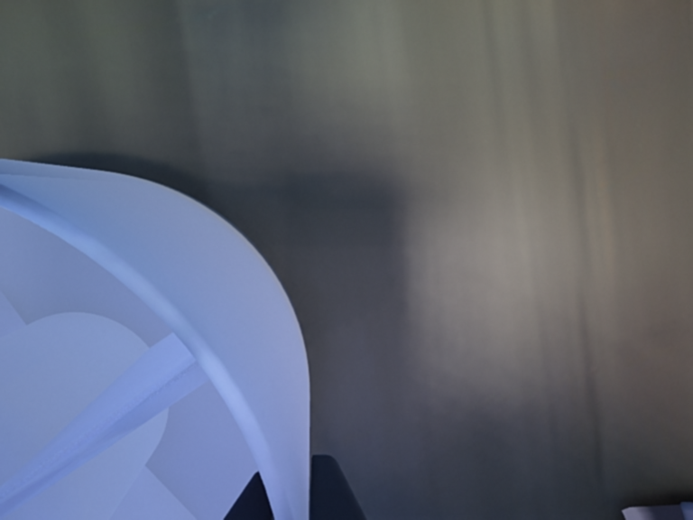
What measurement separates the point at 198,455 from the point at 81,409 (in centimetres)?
5.8

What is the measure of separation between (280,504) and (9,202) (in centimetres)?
4.6

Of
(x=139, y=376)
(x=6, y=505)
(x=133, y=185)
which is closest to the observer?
(x=6, y=505)

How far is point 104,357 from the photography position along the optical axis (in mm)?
160

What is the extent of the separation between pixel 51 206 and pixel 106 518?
78 mm

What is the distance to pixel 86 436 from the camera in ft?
0.306

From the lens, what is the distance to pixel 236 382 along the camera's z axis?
87 mm

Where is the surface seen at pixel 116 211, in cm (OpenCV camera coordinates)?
(-3.3, -0.7, 10.7)

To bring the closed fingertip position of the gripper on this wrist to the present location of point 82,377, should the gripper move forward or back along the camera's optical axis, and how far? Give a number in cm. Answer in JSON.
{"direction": "forward", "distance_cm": 3.5}

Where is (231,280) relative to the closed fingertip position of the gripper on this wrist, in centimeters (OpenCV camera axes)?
(-1.2, -3.1, 1.6)

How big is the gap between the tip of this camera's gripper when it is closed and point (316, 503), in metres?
0.023

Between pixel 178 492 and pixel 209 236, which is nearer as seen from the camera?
pixel 209 236

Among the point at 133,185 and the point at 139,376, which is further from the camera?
the point at 133,185

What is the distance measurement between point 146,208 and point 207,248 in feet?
0.041

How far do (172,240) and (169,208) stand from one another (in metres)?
0.030

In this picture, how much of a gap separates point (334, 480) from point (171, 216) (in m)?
0.061

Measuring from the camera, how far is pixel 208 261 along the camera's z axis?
0.123 meters

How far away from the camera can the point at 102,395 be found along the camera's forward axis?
138 millimetres

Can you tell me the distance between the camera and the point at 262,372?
0.344ft

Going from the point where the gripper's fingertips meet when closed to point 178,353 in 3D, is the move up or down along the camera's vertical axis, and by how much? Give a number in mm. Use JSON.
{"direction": "up", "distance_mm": 20}

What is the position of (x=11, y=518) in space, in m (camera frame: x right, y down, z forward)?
(-0.045, 0.035, 0.100)

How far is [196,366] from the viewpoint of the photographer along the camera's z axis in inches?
3.47

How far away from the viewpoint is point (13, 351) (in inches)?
5.62

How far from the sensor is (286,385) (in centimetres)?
12.2

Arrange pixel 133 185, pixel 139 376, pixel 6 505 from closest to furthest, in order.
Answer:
pixel 6 505 → pixel 139 376 → pixel 133 185

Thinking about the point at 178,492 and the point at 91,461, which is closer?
the point at 91,461

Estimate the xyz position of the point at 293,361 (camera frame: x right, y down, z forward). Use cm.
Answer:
(-1.0, 2.0, 14.5)
